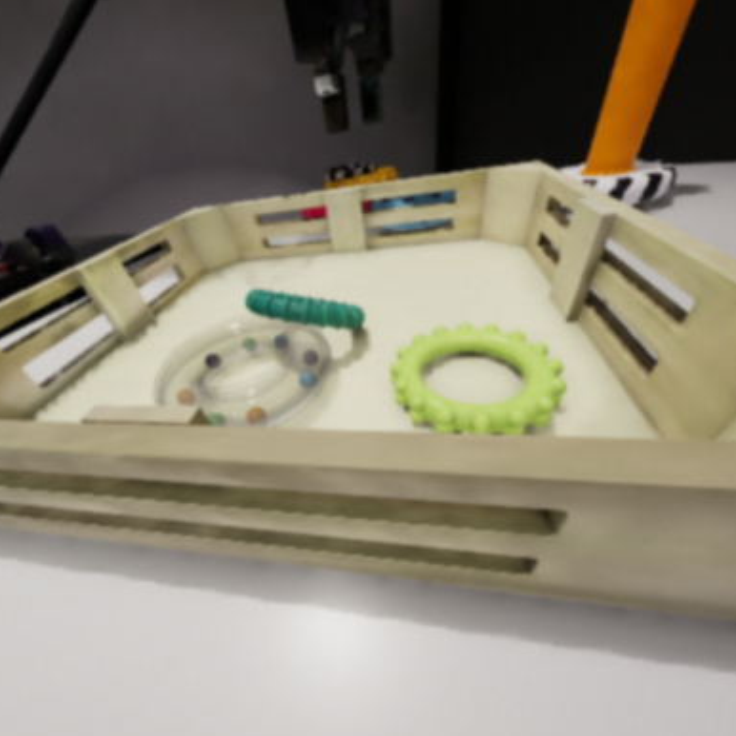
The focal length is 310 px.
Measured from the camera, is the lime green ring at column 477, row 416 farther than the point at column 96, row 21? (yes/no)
no
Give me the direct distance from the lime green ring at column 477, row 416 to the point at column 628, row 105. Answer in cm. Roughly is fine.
34
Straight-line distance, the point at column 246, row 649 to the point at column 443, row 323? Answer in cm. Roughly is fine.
16
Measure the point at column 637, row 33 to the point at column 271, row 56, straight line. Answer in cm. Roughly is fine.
133
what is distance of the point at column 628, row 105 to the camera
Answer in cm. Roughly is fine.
29
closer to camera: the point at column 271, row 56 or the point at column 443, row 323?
point at column 443, row 323
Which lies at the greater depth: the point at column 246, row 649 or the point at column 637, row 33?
point at column 637, row 33
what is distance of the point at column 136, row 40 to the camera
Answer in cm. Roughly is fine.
104
